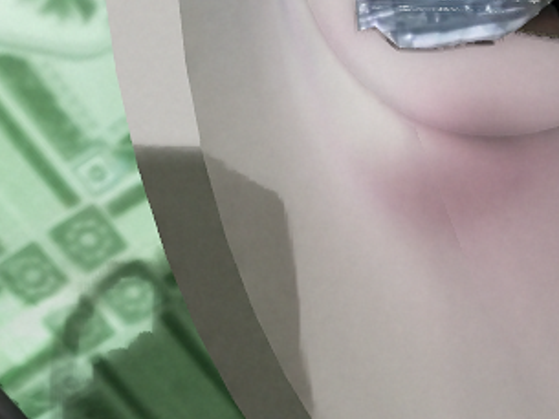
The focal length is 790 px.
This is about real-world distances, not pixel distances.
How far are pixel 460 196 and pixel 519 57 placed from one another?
0.11 metres

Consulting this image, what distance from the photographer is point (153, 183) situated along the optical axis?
110mm

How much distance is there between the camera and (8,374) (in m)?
0.50

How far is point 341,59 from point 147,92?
0.32 m

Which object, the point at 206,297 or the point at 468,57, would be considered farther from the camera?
the point at 468,57

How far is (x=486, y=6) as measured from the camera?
0.40 m

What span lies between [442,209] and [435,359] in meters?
0.12

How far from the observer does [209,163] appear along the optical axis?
112mm

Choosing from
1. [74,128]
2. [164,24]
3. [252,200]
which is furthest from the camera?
[74,128]

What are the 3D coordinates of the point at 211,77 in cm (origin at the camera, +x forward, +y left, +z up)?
(12.2, 1.1, 2.1)

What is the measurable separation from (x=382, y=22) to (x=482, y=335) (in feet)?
0.67

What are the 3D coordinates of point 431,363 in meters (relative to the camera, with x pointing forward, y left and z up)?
(0.212, -0.040, -0.041)

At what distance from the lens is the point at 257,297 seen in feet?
0.41

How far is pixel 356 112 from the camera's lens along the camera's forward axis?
1.168 feet

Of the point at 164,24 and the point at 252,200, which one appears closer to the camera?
the point at 164,24

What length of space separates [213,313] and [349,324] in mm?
66

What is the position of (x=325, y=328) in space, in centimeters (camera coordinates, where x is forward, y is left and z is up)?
(16.1, -0.9, -2.4)

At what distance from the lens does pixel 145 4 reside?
100mm

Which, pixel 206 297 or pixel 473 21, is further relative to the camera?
pixel 473 21

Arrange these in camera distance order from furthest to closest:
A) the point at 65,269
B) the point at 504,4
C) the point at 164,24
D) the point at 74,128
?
the point at 65,269, the point at 74,128, the point at 504,4, the point at 164,24

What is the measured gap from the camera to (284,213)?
16.7 cm

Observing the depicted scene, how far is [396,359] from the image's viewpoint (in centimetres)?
19.5

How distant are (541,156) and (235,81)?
0.983 feet
